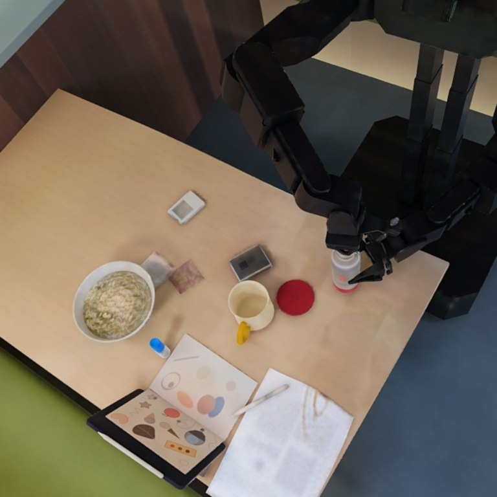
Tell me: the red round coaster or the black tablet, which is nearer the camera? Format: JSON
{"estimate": "black tablet"}
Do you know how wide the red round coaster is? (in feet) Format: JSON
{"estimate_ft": 0.3}
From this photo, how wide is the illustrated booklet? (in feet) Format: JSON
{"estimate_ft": 0.7}
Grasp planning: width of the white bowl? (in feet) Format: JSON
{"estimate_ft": 0.7}
